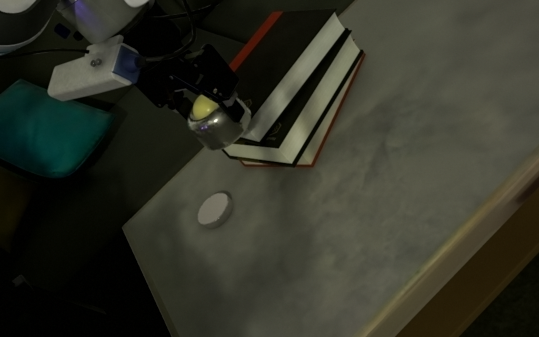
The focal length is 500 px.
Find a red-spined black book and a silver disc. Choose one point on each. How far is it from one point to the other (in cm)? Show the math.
Red-spined black book: at (264, 74), depth ≈ 76.3 cm
Silver disc: at (213, 219), depth ≈ 80.3 cm
Difference across the image ≈ 23.9 cm
Depth difference = 80.3 - 76.3 = 4.0 cm
Straight-line distance = sqrt(difference across the image^2 + depth difference^2) = sqrt(23.9^2 + 4.0^2) = 24.2 cm
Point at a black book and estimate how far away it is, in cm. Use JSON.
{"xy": [290, 130], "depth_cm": 72.6}
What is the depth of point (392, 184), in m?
0.662
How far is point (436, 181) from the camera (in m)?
0.625
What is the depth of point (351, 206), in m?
0.679
